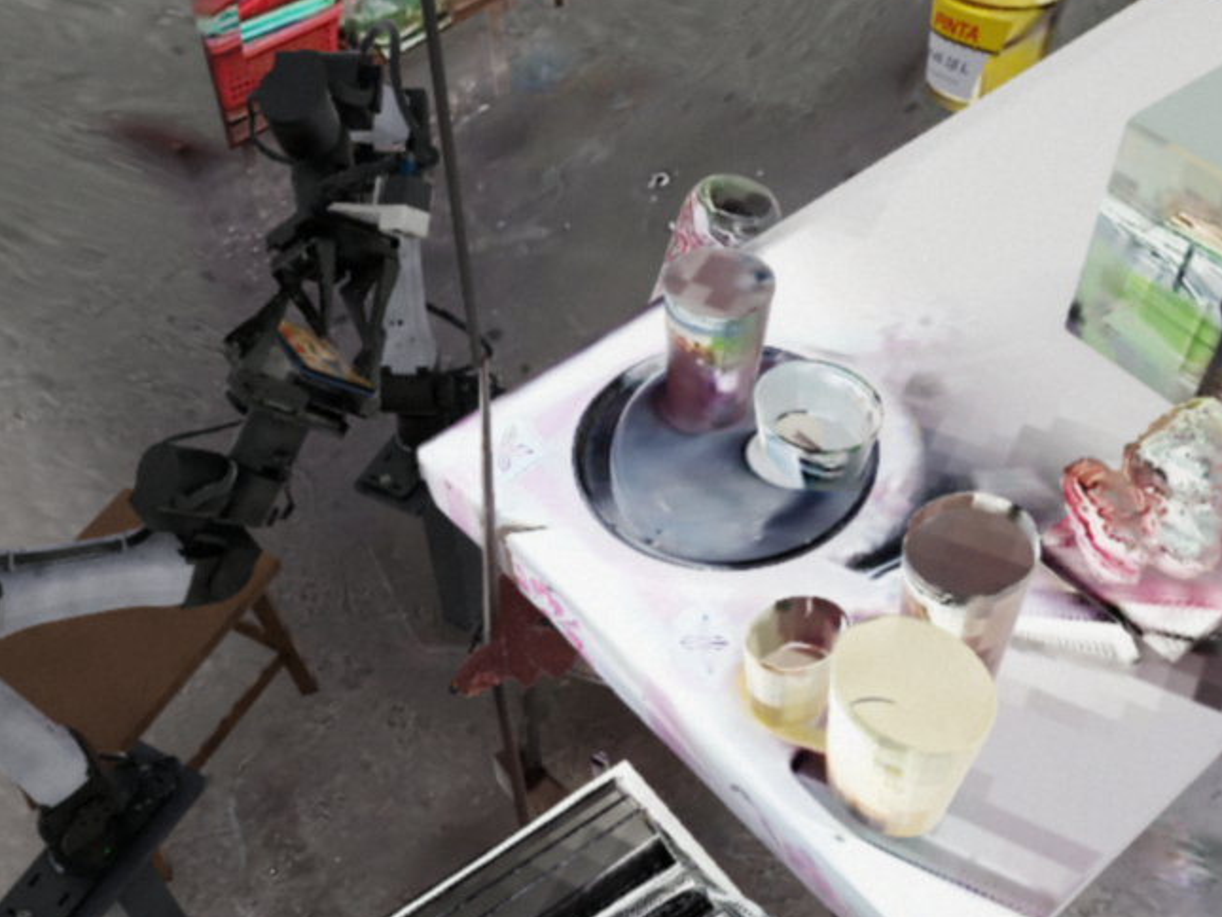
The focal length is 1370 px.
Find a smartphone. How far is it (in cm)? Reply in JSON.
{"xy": [304, 351], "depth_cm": 118.7}
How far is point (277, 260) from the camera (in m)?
1.148
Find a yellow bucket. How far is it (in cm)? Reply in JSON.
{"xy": [980, 29], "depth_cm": 259.2}
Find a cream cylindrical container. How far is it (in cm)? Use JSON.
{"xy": [897, 681], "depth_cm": 101.4}
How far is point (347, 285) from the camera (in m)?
1.199
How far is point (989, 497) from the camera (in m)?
1.025
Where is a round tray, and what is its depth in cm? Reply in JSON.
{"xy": [679, 467], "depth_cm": 125.2}
